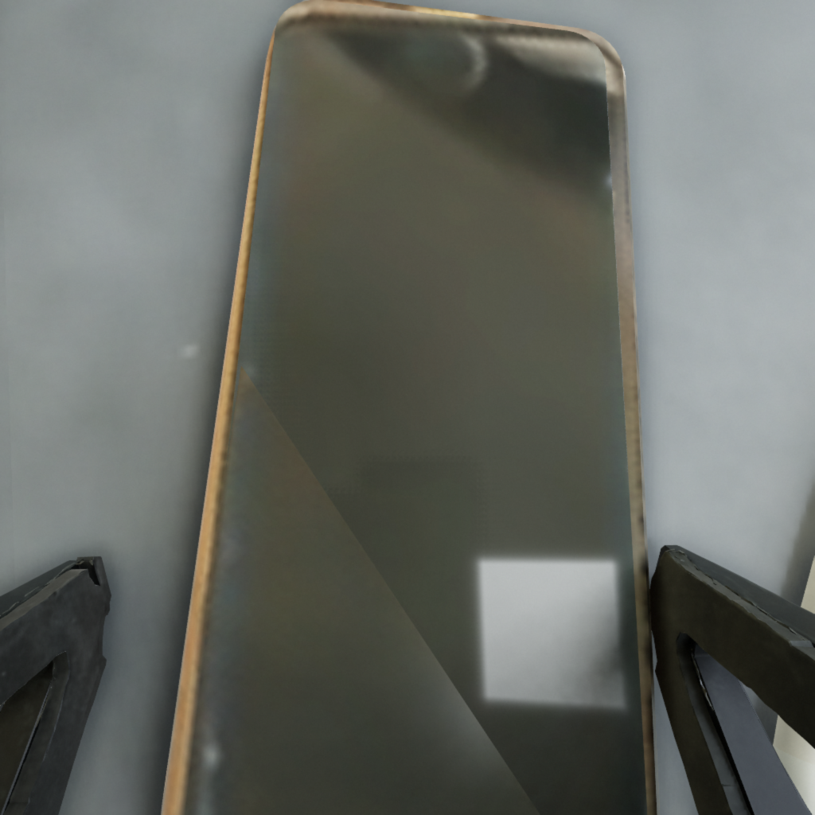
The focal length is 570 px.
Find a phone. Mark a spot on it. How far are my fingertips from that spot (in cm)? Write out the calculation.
Where the fingertips would meet: pixel (380, 582), depth ≈ 9.6 cm
Phone: pixel (477, 654), depth ≈ 8.9 cm
Ahead = object depth - fingertip depth = 8.9 - 9.6 = -0.7 cm
Right of the fingertips ≈ 1.5 cm
Down from the fingertips ≈ 0.9 cm
Distance = sqrt(ahead^2 + right^2 + down^2) = sqrt((-0.7)^2 + 1.5^2 + 0.9^2) = 1.9 cm
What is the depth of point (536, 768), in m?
0.086
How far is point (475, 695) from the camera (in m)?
0.088
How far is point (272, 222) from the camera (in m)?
0.102
